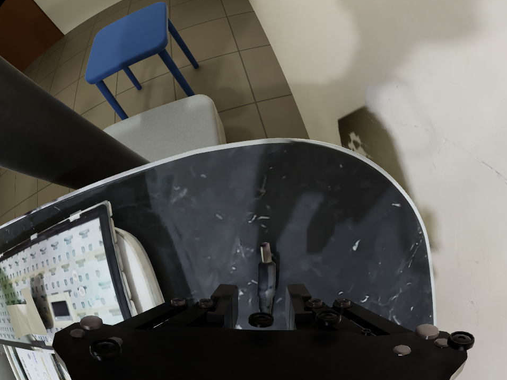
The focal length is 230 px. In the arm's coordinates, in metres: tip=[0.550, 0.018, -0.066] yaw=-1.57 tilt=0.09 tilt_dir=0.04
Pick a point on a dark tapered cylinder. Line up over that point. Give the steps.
Dark tapered cylinder: pixel (264, 277)
Going straight down, the gripper lands at: (263, 288)
Error right in the picture ≈ 0.001 m
Error up in the picture ≈ 0.006 m
Picture right, in the arm's axes = (cos(yaw), sin(yaw)) = (cos(-1.57), sin(-1.57)) = (0.001, -1.000)
Picture up, in the arm's axes = (-sin(yaw), cos(yaw)) = (1.000, 0.001)
Move = error right × picture right + error up × picture up = 0.001 × (0.001, -1.000) + 0.006 × (1.000, 0.001) = (0.006, -0.001) m
Target = tip + move = (0.550, 0.018) + (0.006, -0.001) = (0.556, 0.017) m
Length of the move = √(0.006² + (-0.001)²) = 0.006 m
Lined up to begin with (within 0.02 m)? 0.006 < 0.02, so yes
